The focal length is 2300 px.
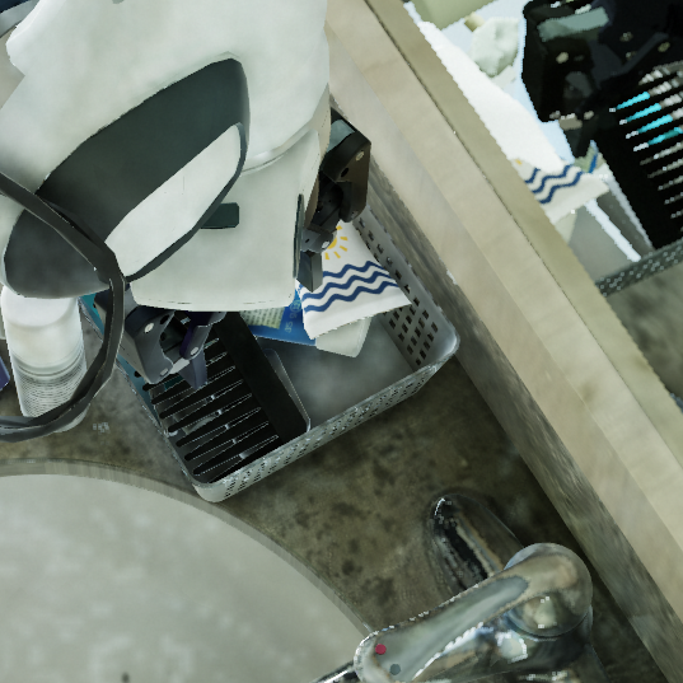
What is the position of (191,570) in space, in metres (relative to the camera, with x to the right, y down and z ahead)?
(-0.079, 0.121, 1.215)

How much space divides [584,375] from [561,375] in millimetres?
12

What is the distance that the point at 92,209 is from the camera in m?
0.771

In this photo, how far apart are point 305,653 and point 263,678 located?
0.032 meters

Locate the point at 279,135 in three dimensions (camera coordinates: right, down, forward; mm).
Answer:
(-24, -78, 871)

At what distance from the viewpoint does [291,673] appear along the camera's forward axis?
4.016 ft

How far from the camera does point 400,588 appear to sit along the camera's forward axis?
1.109 meters

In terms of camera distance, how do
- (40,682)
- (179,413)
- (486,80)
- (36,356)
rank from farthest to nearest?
(40,682) → (179,413) → (36,356) → (486,80)

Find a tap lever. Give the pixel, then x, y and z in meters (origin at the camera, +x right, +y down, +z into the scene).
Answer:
[545,590], at (0.089, 0.109, 1.003)

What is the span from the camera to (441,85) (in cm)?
104.1

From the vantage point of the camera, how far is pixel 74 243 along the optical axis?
752 mm

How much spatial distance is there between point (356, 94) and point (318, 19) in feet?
0.851

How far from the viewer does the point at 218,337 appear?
1.127m

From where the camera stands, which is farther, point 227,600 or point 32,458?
point 227,600

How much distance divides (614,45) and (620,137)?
0.047 meters

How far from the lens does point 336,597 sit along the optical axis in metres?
1.111

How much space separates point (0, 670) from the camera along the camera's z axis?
120.6 cm

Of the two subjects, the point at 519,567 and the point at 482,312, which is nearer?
the point at 519,567
